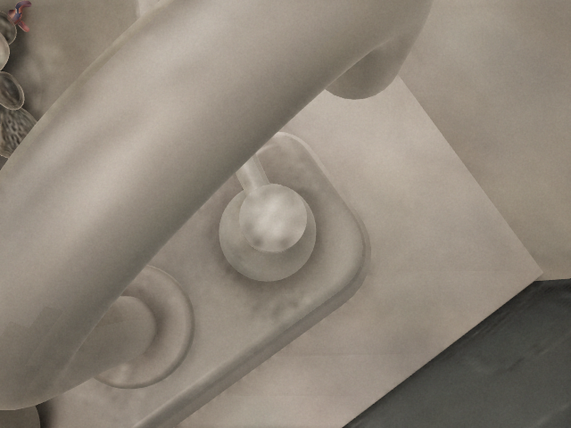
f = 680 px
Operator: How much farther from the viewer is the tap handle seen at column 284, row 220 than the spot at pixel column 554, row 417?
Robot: 0.034 m
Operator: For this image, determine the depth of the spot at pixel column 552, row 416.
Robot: 0.136 m
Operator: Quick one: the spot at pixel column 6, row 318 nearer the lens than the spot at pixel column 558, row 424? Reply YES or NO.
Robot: YES
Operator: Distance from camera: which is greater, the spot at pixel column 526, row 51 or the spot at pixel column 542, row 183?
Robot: the spot at pixel column 542, row 183
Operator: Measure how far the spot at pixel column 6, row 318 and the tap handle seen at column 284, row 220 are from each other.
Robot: 0.103 m
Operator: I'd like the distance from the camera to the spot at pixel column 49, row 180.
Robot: 0.065 m
